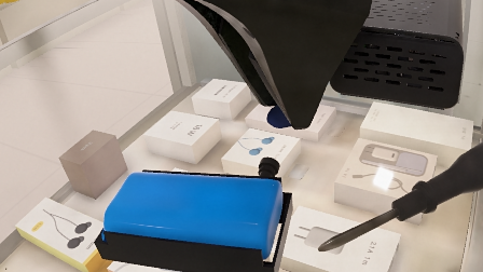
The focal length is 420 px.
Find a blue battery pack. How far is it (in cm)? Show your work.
Pixel: (173, 206)
Endpoints: (112, 199), (289, 223)
Span in pixels = sqrt((289 - 112)^2 + (223 - 199)^2) = 179 px
Real span ≈ 7.4 cm
Depth = focal length * real span / span in pixels = 420 * 7.4 / 179 = 17.4 cm
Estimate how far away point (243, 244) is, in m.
0.149
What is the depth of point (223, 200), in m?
0.162
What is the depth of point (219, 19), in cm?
21.1
